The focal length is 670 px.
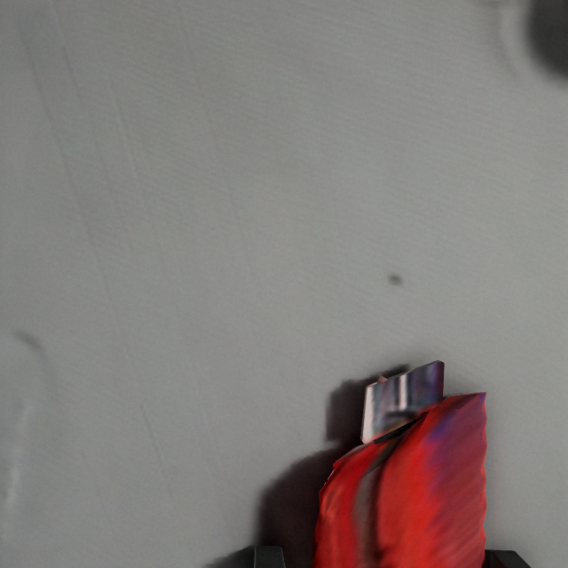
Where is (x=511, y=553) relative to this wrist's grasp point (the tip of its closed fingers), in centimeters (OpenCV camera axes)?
(3.5, -0.8, 0.1)

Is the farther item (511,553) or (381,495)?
(511,553)

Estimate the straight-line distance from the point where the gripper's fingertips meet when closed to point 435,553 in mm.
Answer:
23

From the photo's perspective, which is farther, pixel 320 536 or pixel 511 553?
pixel 511 553

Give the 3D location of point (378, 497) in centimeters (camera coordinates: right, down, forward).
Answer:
(2.4, 5.3, 16.7)

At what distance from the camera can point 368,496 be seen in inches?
6.57

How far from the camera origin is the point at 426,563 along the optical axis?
170 millimetres

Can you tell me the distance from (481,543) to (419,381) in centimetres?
5.0

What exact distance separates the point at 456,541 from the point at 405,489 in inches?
0.93

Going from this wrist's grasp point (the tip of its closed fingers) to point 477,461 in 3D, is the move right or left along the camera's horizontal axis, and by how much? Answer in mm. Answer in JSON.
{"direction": "right", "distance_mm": 24}

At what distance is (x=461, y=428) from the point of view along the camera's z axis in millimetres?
176

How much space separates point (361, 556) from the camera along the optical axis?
16.7cm

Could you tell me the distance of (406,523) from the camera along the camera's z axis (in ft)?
0.551

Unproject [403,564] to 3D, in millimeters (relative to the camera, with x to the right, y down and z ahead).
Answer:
(30, 70, 168)

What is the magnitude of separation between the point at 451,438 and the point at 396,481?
0.019 metres

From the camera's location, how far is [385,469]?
0.168m

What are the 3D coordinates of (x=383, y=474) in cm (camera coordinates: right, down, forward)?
(2.5, 4.8, 16.8)

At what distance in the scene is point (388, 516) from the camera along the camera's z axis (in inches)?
6.56

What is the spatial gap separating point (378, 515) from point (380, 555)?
0.010 meters

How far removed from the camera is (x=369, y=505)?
166mm

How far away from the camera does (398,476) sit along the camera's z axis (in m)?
0.167
